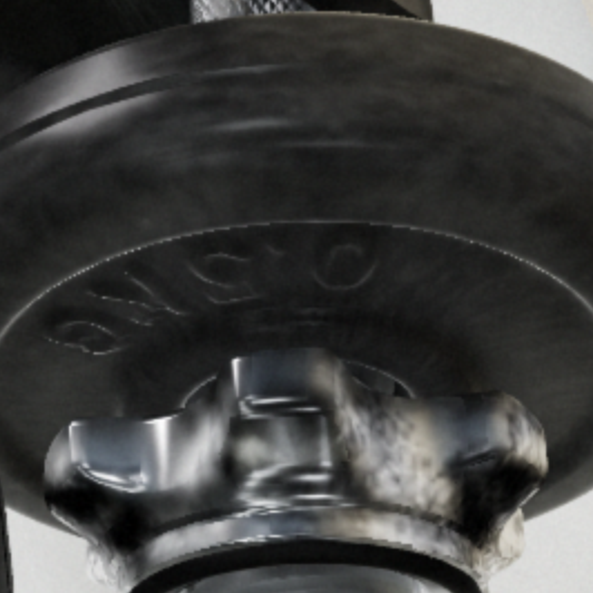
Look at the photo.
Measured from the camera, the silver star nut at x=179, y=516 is 0.10 metres away.
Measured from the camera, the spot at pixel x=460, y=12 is 0.56 metres away.
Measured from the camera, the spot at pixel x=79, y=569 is 0.51 metres away.
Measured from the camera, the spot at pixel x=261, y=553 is 0.10 metres away.
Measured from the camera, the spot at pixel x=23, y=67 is 0.14 metres away.
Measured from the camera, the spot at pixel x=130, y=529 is 0.10 metres away.
